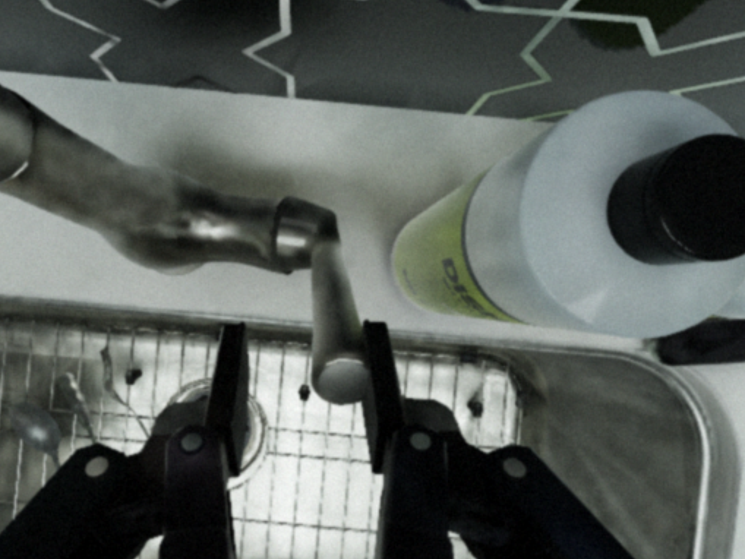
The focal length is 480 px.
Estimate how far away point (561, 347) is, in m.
0.315
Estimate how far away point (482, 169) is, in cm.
29.1
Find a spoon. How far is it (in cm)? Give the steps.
Position in the image: (22, 423)
Edges: (13, 404), (58, 449)
Size in pixels = √((58 - 13)² + (449 - 404)²) = 64 px
Actual size ≈ 6.5 cm
Distance = focal length × actual size / size in pixels = 480 × 6.5 / 64 = 48.8 cm
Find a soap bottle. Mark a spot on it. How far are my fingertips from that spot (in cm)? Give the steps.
Where the fingertips would meet: at (305, 344), depth ≈ 14.6 cm
Soap bottle: at (510, 230), depth ≈ 12.4 cm
Forward = object depth - fingertip depth = 12.4 - 14.6 = -2.2 cm
Right of the fingertips ≈ 5.3 cm
Down from the fingertips ≈ -3.1 cm
Straight-line distance = √(forward² + right² + down²) = √((-2.2)² + 5.3² + (-3.1)²) = 6.5 cm
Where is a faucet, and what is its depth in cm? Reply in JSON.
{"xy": [154, 223], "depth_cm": 20.5}
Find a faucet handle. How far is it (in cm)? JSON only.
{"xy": [319, 237], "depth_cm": 20.8}
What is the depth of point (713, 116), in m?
0.118
